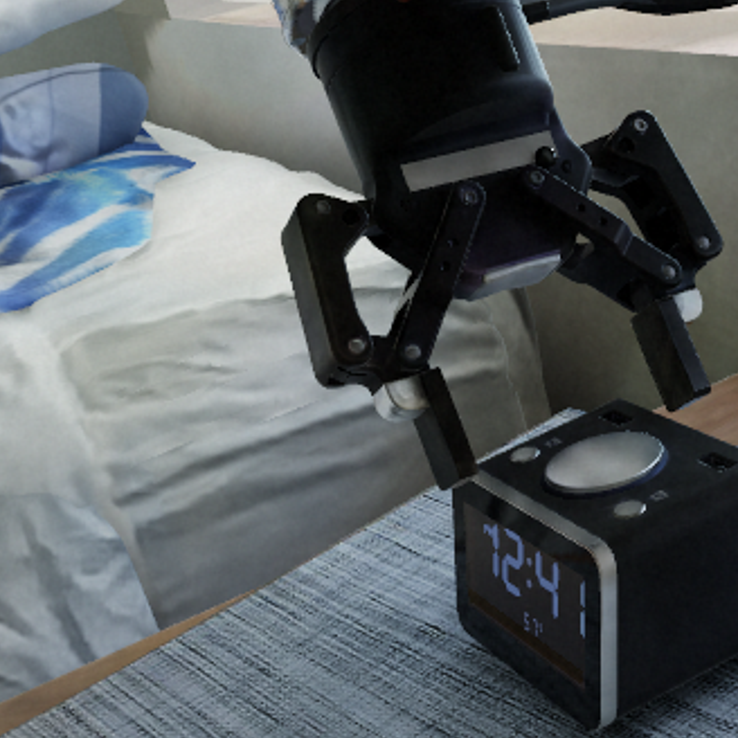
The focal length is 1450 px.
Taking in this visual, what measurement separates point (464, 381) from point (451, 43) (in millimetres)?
415

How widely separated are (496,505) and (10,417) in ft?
1.42

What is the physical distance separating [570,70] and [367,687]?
556mm

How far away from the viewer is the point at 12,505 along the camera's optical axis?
2.635ft

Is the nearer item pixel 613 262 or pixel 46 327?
pixel 613 262

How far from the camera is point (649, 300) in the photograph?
51.0 centimetres

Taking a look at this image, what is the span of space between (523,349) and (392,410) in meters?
0.47

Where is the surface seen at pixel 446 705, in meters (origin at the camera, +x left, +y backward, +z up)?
(-0.027, -0.490, -0.115)

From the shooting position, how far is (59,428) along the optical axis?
2.698 ft

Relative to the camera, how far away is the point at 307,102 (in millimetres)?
1518

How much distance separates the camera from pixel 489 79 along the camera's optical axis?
48.0 centimetres

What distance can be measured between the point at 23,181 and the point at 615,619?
3.654ft

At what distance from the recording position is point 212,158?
135.9 cm

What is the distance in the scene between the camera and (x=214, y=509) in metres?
0.84

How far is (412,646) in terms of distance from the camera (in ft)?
1.74

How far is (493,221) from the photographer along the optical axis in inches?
19.49

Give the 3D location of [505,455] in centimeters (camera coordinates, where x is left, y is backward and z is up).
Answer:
(-4.8, -50.5, -3.0)

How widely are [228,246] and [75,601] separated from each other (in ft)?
1.11

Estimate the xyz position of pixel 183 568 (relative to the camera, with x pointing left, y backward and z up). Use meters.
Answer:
(0.108, -0.841, -0.116)
